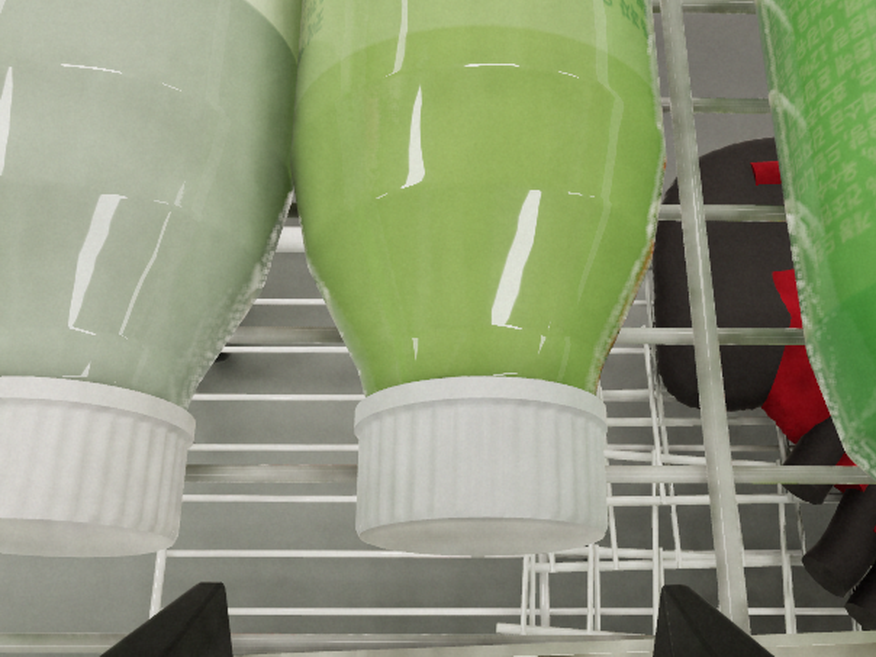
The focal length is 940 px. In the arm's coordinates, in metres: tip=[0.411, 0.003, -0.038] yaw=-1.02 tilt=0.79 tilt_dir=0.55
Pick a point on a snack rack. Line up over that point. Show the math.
Snack rack: at (679, 103)
Where the gripper would land: (446, 637)
Gap right in the picture ≈ 0.041 m
Gap up in the picture ≈ 0.092 m
Picture right, in the arm's axes = (cos(yaw), sin(yaw)) = (cos(-1.02), sin(-1.02)) = (0.523, -0.852)
Picture up, in the arm's axes = (-sin(yaw), cos(yaw)) = (0.852, 0.523)
Move = gap right × picture right + gap up × picture up = 0.041 × (0.523, -0.852) + 0.092 × (0.852, 0.523) = (0.100, 0.013) m
Target = tip + move = (0.411, 0.003) + (0.100, 0.013) = (0.511, 0.016) m
Length of the move = √(0.100² + 0.013²) = 0.101 m
Lined up already (within 0.02 m)? 0.101 ≥ 0.02, so no
